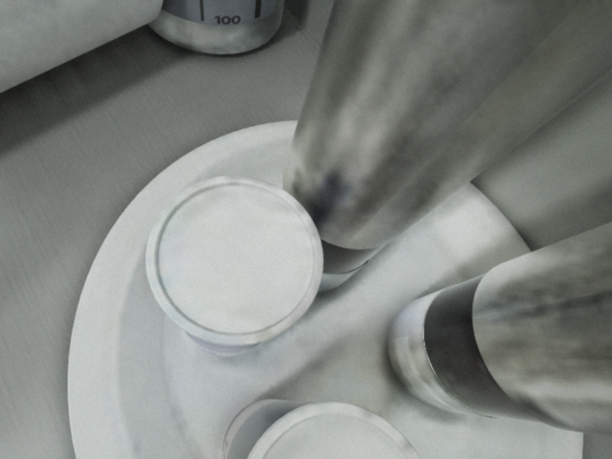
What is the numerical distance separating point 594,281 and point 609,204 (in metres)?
0.11

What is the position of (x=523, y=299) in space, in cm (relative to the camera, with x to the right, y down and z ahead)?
(5.9, 1.9, 9.5)

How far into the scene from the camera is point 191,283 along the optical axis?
2.80 inches

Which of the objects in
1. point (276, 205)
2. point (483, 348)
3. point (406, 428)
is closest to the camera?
point (276, 205)

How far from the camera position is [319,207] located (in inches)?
3.84

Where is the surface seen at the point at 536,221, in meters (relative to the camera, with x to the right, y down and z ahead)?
(0.120, -0.004, 0.185)

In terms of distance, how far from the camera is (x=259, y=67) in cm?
22.5

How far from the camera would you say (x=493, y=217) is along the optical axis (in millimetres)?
197

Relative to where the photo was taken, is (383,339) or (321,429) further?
(383,339)

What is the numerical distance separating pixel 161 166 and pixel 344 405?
158mm

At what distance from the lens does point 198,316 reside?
2.71 inches

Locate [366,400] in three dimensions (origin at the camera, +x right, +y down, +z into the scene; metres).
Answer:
(0.027, 0.079, 0.154)

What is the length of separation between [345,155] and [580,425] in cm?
9.4

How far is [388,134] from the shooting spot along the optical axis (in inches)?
2.54

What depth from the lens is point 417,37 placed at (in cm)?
4.9

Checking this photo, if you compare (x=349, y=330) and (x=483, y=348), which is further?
(x=349, y=330)

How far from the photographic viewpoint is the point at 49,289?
0.14m

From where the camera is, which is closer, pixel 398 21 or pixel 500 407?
pixel 398 21

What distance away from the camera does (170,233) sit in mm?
74

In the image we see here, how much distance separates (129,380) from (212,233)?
9.0cm

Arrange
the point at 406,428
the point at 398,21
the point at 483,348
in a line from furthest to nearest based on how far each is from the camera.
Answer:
the point at 406,428 > the point at 483,348 > the point at 398,21
